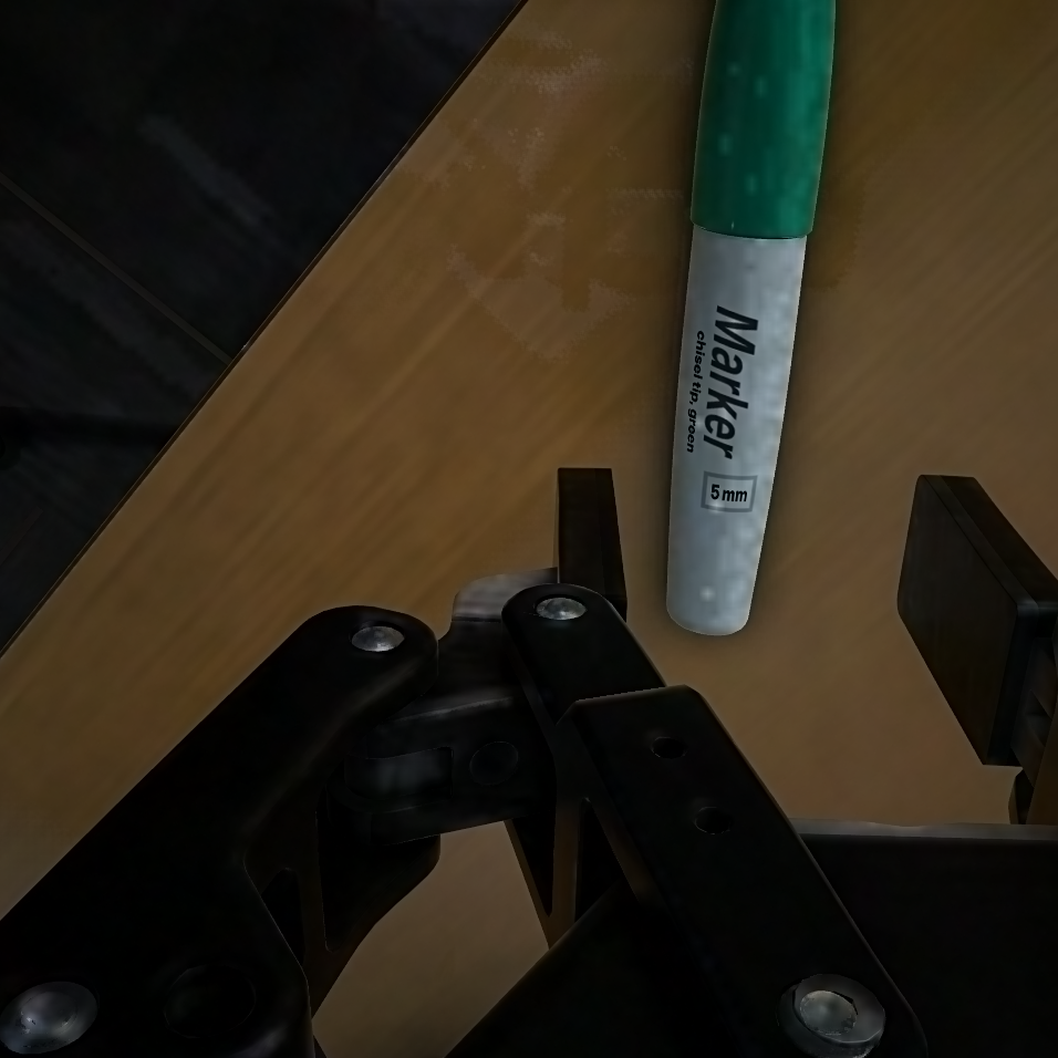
[request] Does the green marker at (758,278) have a width larger than 0.35 inches?
[reply] yes
